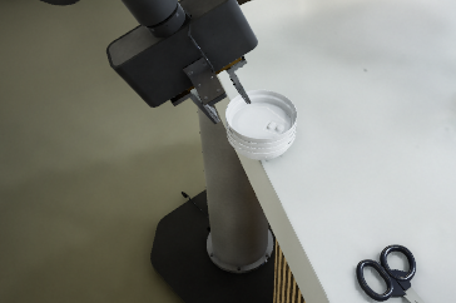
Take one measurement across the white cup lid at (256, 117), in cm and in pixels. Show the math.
Physical size ≈ 9.3 cm
Edges: (225, 117), (296, 117)
Apparent size = 296 − 225 = 71 px
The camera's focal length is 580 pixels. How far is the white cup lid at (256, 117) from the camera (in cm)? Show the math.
Distance from the camera = focal length × physical size ÷ apparent size = 580 × 9.3 ÷ 71 = 76.0 cm
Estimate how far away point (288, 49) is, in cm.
92.4
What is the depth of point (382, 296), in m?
0.621
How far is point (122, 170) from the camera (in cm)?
211.4
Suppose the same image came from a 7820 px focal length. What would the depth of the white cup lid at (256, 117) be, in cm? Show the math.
Distance from the camera = focal length × physical size ÷ apparent size = 7820 × 9.3 ÷ 71 = 1024.3 cm
